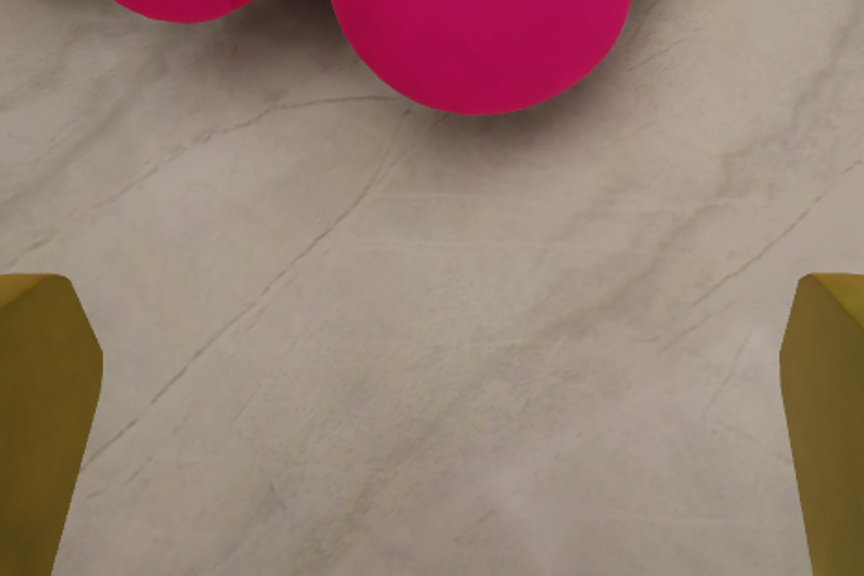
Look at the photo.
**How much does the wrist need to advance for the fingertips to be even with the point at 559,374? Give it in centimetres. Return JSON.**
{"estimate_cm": 4.7}

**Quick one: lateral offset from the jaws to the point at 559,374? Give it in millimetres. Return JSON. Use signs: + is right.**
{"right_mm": 14}

